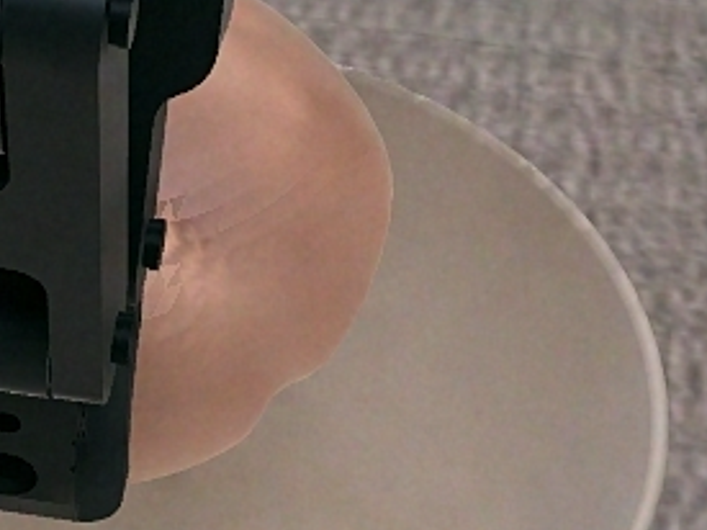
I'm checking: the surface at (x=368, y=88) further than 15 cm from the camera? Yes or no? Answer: Yes.
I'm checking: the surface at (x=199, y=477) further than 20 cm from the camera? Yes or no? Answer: Yes.
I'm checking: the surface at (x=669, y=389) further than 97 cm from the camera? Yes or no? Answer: No.
